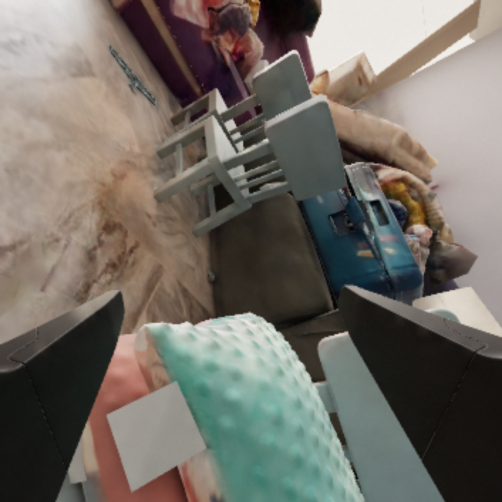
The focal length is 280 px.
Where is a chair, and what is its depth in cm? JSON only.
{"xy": [323, 172], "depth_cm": 99.2}
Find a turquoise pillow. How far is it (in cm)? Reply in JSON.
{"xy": [262, 408], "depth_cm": 20.7}
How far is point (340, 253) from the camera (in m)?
1.039
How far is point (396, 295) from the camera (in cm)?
93.9
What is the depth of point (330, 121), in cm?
82.2
